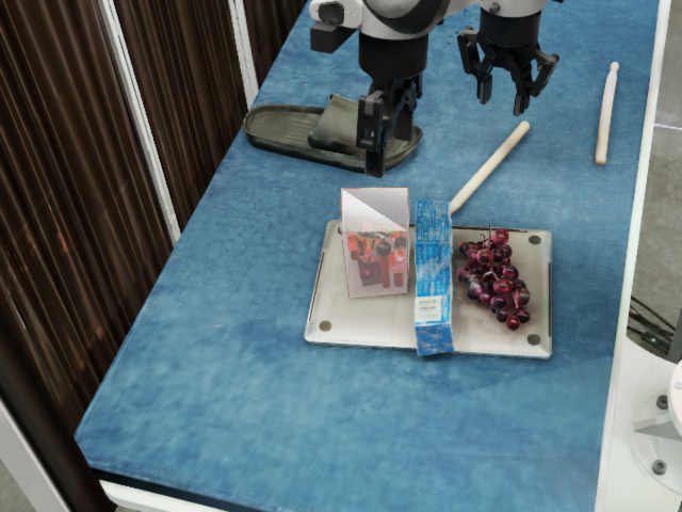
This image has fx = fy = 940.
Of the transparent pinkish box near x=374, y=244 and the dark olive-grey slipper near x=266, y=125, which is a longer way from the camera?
The dark olive-grey slipper
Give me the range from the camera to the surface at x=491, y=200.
131 centimeters
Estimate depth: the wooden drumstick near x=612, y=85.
143 centimeters
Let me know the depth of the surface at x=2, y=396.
65 centimeters
